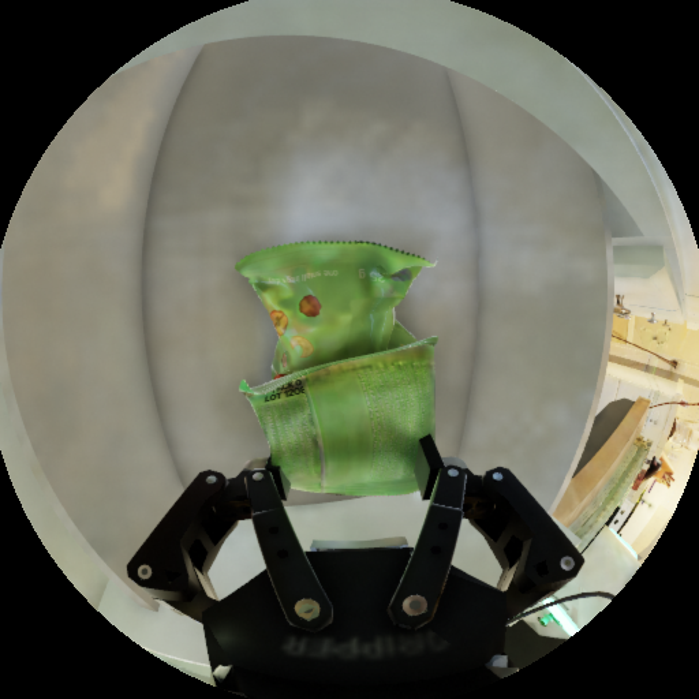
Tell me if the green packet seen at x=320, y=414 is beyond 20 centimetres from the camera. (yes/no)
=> no
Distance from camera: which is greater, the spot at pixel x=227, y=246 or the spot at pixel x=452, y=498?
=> the spot at pixel x=227, y=246
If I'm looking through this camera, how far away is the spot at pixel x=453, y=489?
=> roughly 7.6 centimetres
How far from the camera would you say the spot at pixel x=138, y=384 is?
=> roughly 10.5 centimetres
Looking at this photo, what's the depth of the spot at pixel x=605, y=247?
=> roughly 6.2 centimetres
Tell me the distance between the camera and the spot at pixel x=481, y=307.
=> roughly 15.7 centimetres
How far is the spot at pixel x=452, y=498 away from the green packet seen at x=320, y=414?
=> roughly 6.0 centimetres
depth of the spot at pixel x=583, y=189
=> roughly 6.3 centimetres
